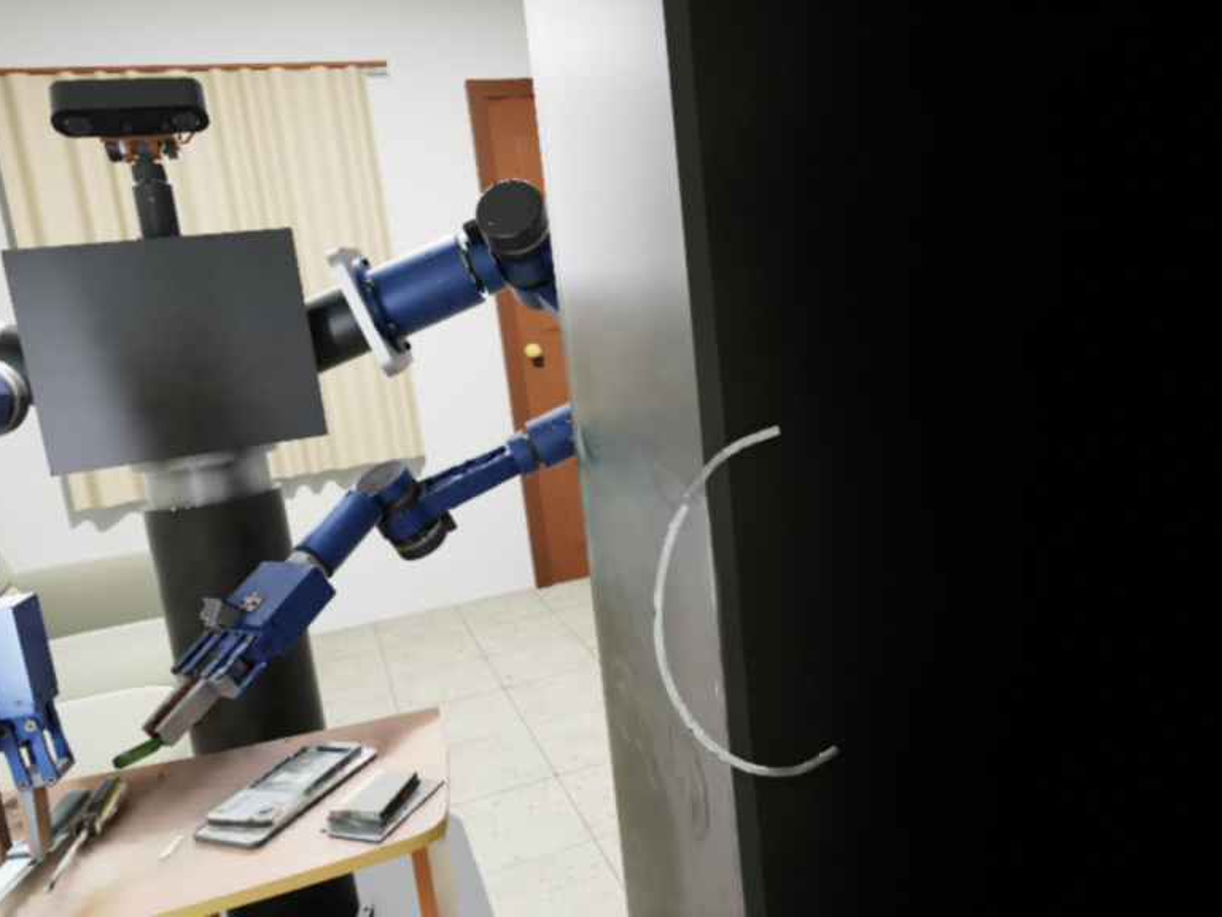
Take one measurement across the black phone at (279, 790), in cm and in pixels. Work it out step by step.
True size ≈ 12.8 cm
Edge pixels: (230, 826), (350, 741)
Size in pixels = √((350 - 230)² + (826 - 741)²) = 147 px
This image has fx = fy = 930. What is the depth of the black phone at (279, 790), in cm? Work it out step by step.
Depth = focal length · true size / size in pixels = 930 · 12.8 / 147 = 81.0 cm
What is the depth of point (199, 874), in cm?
68.7
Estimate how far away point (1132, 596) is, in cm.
70.7
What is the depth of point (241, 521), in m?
1.094
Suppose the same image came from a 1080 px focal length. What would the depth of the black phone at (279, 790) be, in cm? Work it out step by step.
Depth = focal length · true size / size in pixels = 1080 · 12.8 / 147 = 94.0 cm
